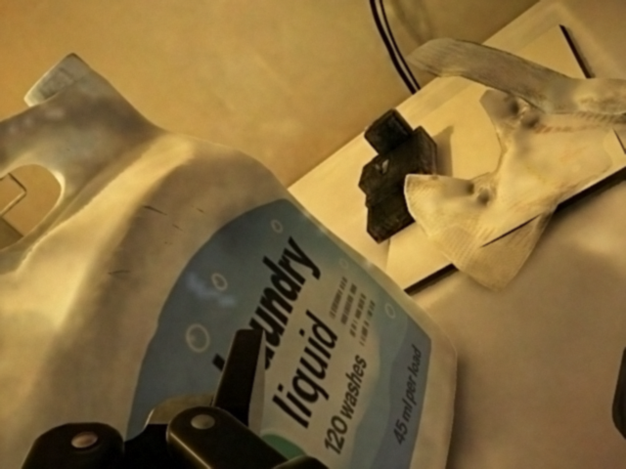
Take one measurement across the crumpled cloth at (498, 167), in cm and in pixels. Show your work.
True span ≈ 14.9 cm
Edge pixels: (471, 278), (526, 59)
Span in the image = sqrt((526 - 471)^2 + (278 - 59)^2) = 226 px
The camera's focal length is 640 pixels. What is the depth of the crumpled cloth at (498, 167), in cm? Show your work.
Depth = focal length * true span / span in the image = 640 * 14.9 / 226 = 42.2 cm
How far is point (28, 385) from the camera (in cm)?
20.0
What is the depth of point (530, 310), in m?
0.355
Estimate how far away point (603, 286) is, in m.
0.329
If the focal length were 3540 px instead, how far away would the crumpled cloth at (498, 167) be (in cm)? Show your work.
Depth = focal length * true span / span in the image = 3540 * 14.9 / 226 = 233.4 cm
